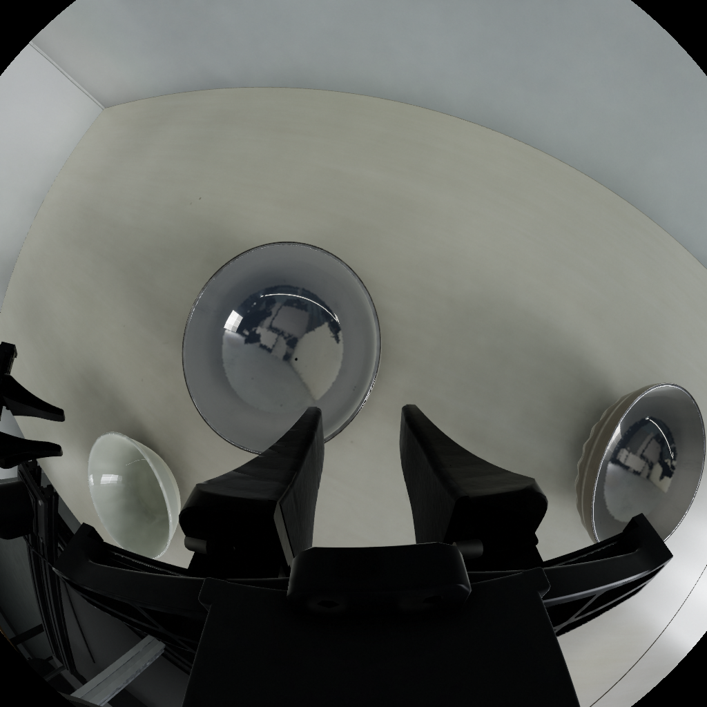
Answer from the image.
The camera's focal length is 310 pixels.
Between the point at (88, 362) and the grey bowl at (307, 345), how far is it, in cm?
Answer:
31.9 cm.
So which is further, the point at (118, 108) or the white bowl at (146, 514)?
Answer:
The point at (118, 108).
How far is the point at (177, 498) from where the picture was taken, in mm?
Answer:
236 mm.
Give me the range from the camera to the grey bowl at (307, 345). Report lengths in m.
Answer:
0.247 m.
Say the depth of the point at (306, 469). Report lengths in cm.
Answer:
8.5 cm.
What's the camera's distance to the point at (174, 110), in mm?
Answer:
342 mm.
